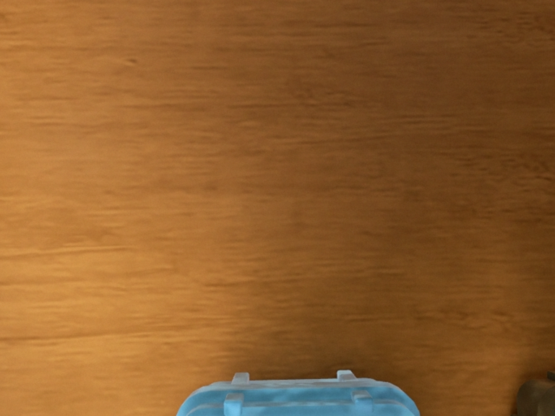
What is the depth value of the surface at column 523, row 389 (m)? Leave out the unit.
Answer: 0.214
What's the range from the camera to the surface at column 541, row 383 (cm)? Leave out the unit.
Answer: 21.1
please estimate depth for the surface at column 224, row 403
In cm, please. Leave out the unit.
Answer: 16.0
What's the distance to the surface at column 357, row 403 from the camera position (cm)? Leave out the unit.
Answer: 16.0
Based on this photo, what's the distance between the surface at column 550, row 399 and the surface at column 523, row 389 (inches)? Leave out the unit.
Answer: 1.1
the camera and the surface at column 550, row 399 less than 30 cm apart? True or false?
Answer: True.
